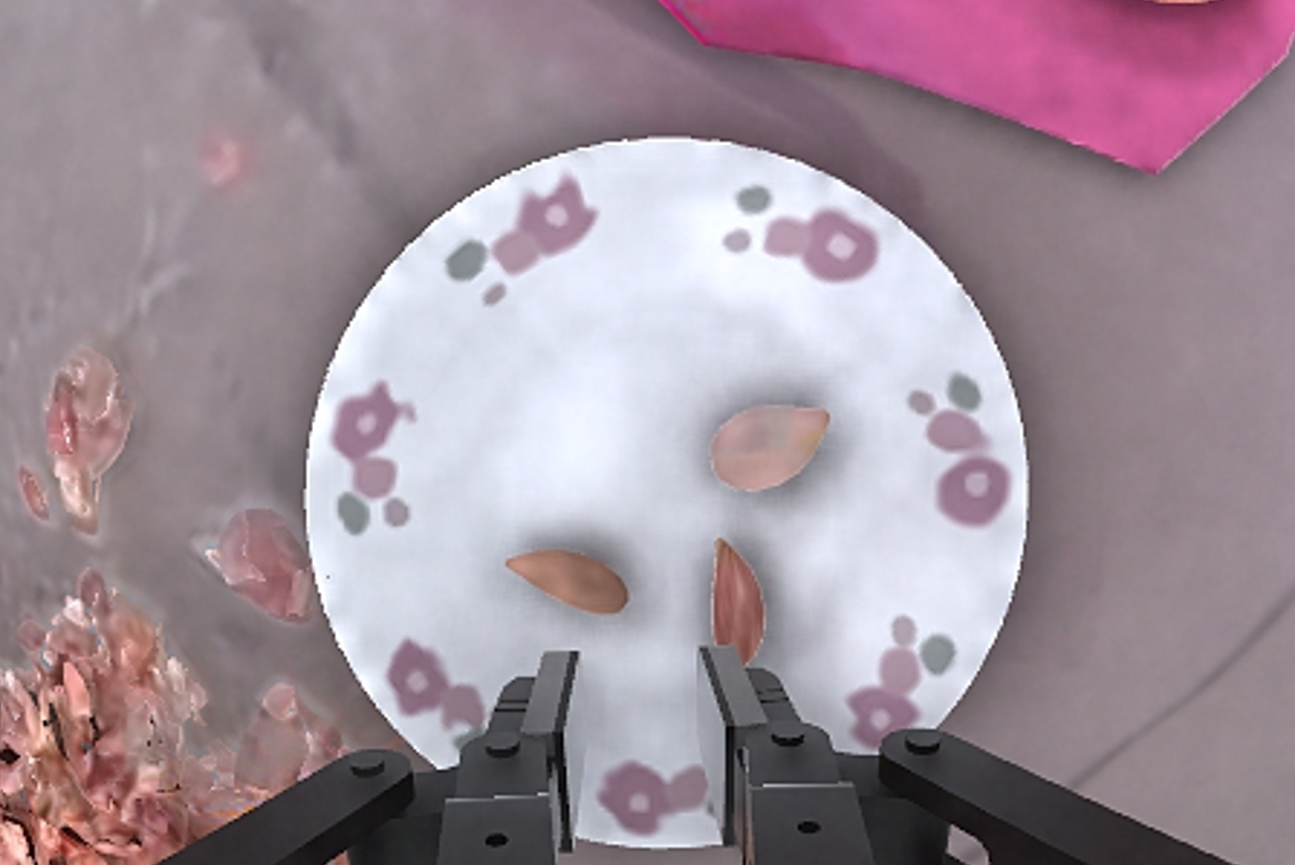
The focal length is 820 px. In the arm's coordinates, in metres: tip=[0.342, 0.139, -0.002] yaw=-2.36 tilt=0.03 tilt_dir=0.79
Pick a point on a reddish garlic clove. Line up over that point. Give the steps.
Reddish garlic clove: at (744, 626)
Spot straight below the gripper: (642, 634)
Error right in the picture ≈ 0.023 m
Error up in the picture ≈ 0.004 m
Picture right, in the arm's axes = (cos(yaw), sin(yaw)) = (cos(-2.36), sin(-2.36)) = (-0.710, -0.704)
Picture up, in the arm's axes = (-sin(yaw), cos(yaw)) = (0.704, -0.710)
Move = error right × picture right + error up × picture up = 0.023 × (-0.710, -0.704) + 0.004 × (0.704, -0.710) = (-0.014, -0.019) m
Target = tip + move = (0.342, 0.139) + (-0.014, -0.019) = (0.328, 0.120) m
Length of the move = √((-0.014)² + (-0.019)²) = 0.024 m
Lined up before moving (within 0.02 m)? 0.024 ≥ 0.02, so no
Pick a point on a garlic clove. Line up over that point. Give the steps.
Garlic clove: at (776, 458)
Spot straight below the gripper: (642, 634)
Error right in the picture ≈ 0.029 m
Error up in the picture ≈ 0.042 m
Picture right, in the arm's axes = (cos(yaw), sin(yaw)) = (cos(-2.36), sin(-2.36)) = (-0.710, -0.704)
Picture up, in the arm's axes = (-sin(yaw), cos(yaw)) = (0.704, -0.710)
Move = error right × picture right + error up × picture up = 0.029 × (-0.710, -0.704) + 0.042 × (0.704, -0.710) = (0.009, -0.050) m
Target = tip + move = (0.342, 0.139) + (0.009, -0.050) = (0.351, 0.089) m
Length of the move = √(0.009² + (-0.050)²) = 0.051 m
Lined up before moving (within 0.02 m)? 0.051 ≥ 0.02, so no
